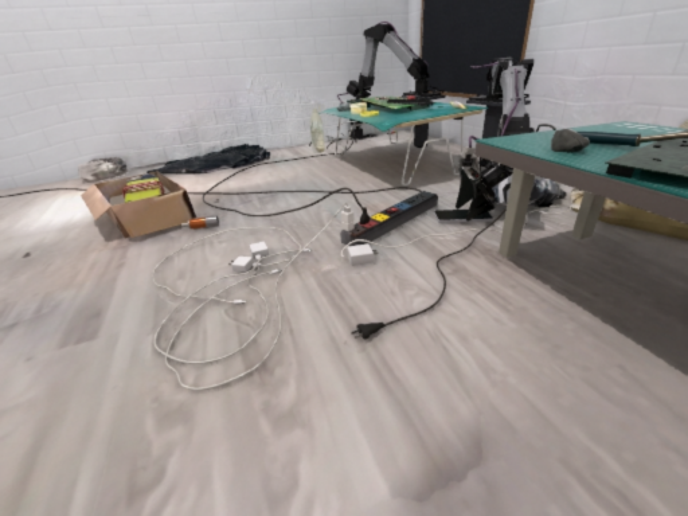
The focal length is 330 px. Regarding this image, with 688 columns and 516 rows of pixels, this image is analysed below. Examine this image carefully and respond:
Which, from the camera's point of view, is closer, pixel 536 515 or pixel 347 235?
pixel 536 515

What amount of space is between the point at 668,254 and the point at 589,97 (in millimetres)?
631

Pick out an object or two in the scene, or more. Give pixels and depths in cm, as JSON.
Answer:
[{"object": "dark grey power strip", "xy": [399, 210], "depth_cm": 97.7}, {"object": "cardboard box", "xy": [167, 211], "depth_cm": 101.6}, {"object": "black garment", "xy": [190, 165], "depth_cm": 157.5}]

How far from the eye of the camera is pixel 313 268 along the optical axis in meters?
0.804

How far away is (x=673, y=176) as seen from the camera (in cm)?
44.5

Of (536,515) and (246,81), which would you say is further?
(246,81)

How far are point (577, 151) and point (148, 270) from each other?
0.960 meters

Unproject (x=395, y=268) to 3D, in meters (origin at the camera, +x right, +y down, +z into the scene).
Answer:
(0.123, 0.024, 0.785)

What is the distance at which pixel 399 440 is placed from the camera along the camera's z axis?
43.5 cm

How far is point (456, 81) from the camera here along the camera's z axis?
5.517 ft

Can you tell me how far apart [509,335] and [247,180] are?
3.937ft

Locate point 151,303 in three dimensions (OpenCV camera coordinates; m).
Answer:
(-0.420, 0.098, 0.717)

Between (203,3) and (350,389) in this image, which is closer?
(350,389)

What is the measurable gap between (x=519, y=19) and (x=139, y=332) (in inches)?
64.64

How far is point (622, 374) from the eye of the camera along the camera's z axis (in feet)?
1.651

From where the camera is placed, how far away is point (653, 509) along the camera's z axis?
356 mm

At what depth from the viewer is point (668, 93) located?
0.913m

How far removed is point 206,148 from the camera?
1.773m
